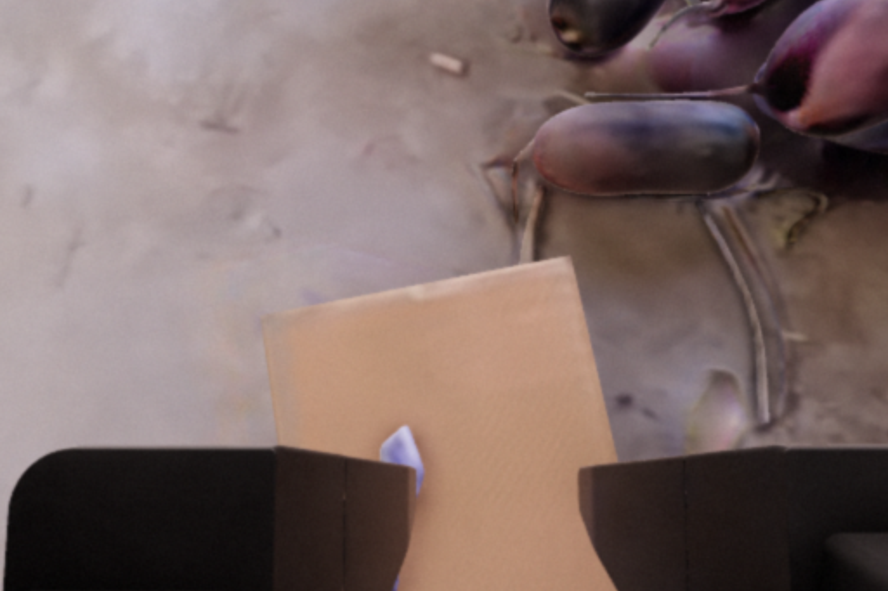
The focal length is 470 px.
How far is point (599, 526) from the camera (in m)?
0.100
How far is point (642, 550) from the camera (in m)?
0.082
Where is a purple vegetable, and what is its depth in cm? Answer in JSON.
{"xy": [713, 132], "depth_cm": 29.8}
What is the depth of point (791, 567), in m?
0.050
